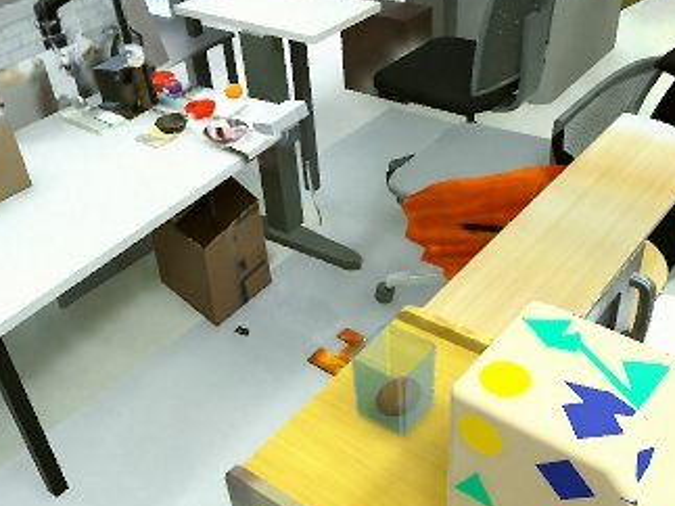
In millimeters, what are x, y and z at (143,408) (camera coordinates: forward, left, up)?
(2153, 555, -444)

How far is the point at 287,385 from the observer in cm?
219.1

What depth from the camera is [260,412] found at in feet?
6.927

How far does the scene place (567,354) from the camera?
1.762 feet

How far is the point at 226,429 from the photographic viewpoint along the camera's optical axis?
206.9cm

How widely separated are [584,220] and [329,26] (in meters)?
1.467

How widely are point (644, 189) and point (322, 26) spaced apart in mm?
1442

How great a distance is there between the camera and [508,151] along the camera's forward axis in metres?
2.258

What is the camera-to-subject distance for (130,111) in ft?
7.613

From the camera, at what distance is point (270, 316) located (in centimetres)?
244.8

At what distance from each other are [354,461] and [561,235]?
455 mm

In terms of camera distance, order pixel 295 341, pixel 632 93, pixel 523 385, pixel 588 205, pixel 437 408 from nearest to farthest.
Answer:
pixel 523 385 < pixel 437 408 < pixel 588 205 < pixel 632 93 < pixel 295 341

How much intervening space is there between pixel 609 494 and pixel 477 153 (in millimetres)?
1859

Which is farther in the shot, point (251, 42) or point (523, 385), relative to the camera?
point (251, 42)

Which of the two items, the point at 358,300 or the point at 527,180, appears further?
the point at 358,300

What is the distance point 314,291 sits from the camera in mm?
2538

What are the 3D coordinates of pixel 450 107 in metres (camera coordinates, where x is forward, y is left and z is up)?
(2.577, -0.368, 0.476)
